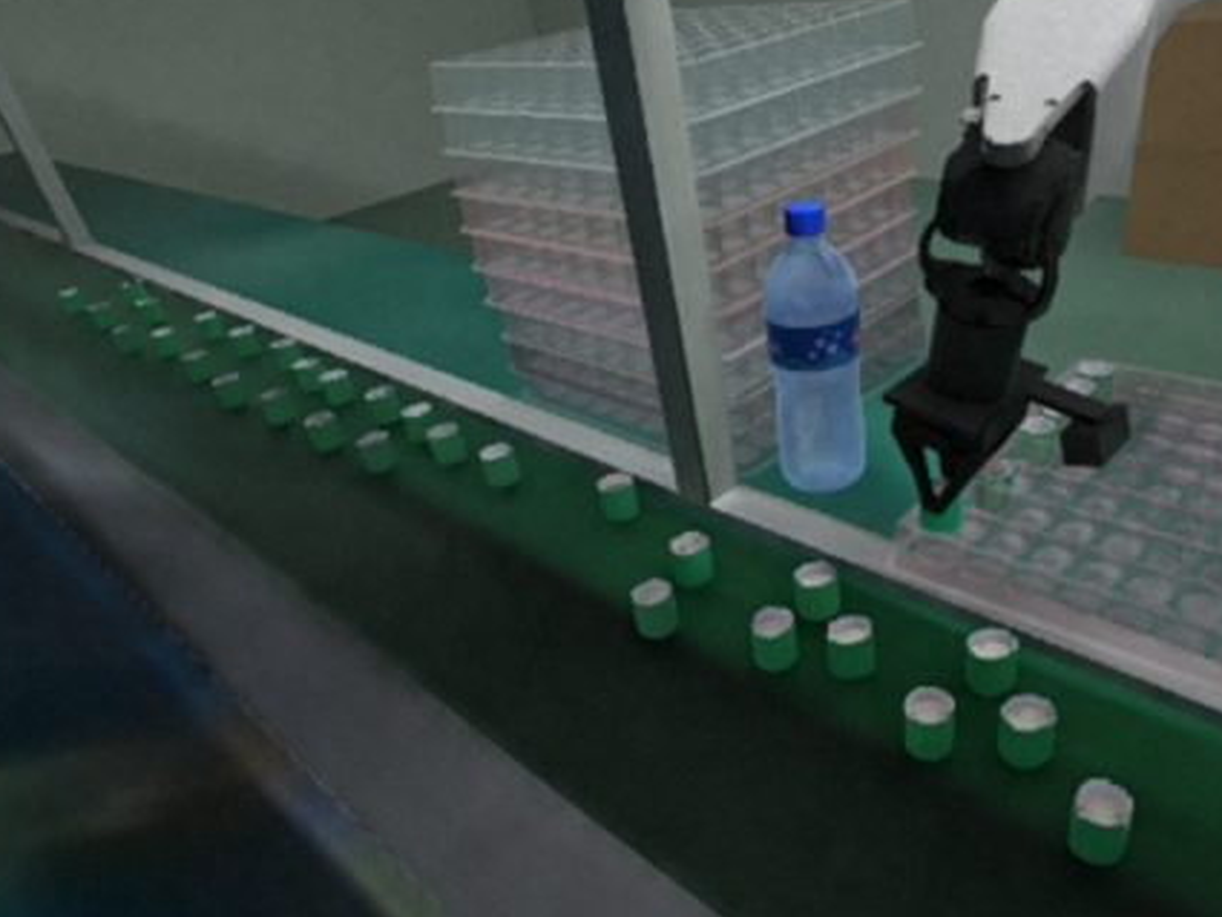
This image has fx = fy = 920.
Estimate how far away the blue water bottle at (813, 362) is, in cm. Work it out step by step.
Real size ≈ 7.0 cm
Edge pixels: (771, 366), (859, 359)
Apparent size = √((859 − 771)² + (366 − 359)²) = 88 px
Depth = focal length × real size / apparent size = 920 × 7.0 / 88 = 73.2 cm
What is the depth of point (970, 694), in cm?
60.1
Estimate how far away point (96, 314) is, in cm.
142.5
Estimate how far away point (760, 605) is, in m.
0.70
